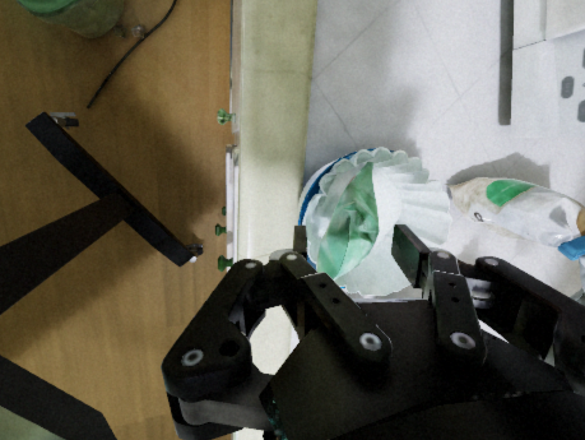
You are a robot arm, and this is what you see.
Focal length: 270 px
Input: Can you tell how far the green packet at (352, 231) is from the camera? (Unit: m)
Output: 0.155
Input: The green-topped container at (105, 7) is how far from the camera? (Unit: m)
Output: 0.792
Input: does the point at (292, 290) sit closer to the lens than the point at (204, 44) does
True or false?
Output: true
Input: Could you estimate how far the point at (222, 262) is from the camera? (Unit: m)
Output: 0.546
Input: The point at (502, 293) is it farther from camera than the point at (325, 394)? True or false?
Output: true
Input: depth from camera for the point at (281, 379)
(Unit: m)
Output: 0.073
Input: What's the depth to the point at (139, 351)? (Unit: m)
Output: 1.251
